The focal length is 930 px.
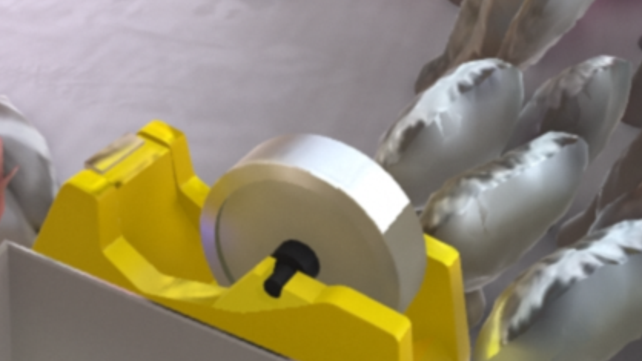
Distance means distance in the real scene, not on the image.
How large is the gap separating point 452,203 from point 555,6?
7.30 inches

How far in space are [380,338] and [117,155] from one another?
5.24 inches

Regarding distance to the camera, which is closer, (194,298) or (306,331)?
(306,331)

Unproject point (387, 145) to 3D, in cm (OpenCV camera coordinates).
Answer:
(3.2, -1.7, 45.7)

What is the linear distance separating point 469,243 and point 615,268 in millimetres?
68

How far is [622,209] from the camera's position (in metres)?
0.395

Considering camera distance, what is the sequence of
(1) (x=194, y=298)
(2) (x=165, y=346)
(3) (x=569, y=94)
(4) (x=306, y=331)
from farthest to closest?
(3) (x=569, y=94) → (1) (x=194, y=298) → (4) (x=306, y=331) → (2) (x=165, y=346)

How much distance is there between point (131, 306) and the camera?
0.298m

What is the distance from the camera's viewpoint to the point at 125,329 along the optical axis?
306 mm

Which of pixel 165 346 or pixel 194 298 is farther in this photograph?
pixel 194 298

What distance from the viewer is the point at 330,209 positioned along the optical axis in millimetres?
325

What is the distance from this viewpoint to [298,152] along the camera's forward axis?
1.076 feet

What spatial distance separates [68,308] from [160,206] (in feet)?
0.286

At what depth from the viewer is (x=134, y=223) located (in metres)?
0.375

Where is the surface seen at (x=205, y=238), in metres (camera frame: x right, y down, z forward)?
(-0.045, 0.023, 0.358)

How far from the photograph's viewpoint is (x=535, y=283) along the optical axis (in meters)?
0.334

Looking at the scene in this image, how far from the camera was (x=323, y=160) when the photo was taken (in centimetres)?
32.4
